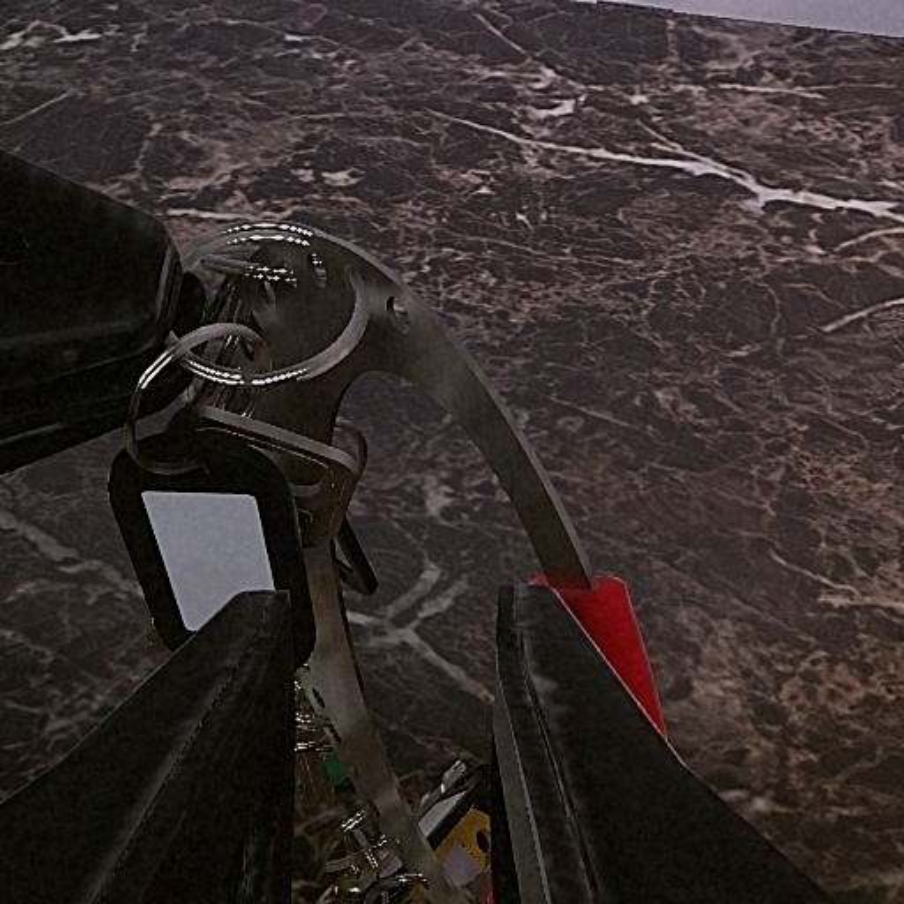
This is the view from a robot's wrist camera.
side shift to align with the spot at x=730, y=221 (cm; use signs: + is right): 11.5
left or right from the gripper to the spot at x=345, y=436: left
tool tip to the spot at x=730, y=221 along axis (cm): 32.8
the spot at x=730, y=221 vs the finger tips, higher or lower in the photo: higher
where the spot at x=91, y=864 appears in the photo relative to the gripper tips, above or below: below
